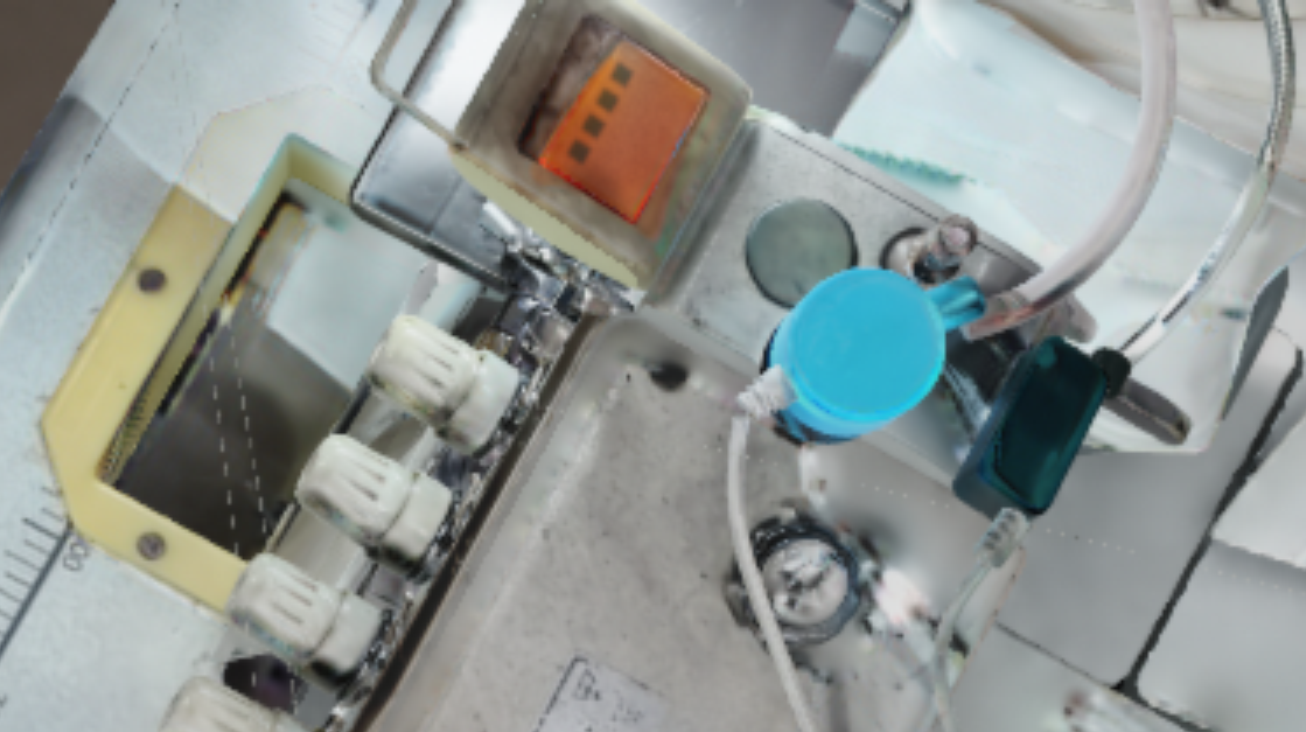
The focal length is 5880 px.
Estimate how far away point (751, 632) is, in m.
1.404
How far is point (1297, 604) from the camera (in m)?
1.650
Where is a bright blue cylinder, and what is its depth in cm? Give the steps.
Location: (877, 316)
Edges: (798, 303), (927, 395)
Apparent span = √((927 − 798)² + (395 − 303)²) = 158 px
True span ≈ 3.6 cm
Distance from the camera = focal length × true span ÷ apparent span = 5880 × 3.6 ÷ 158 = 134.0 cm
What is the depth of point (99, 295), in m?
1.599
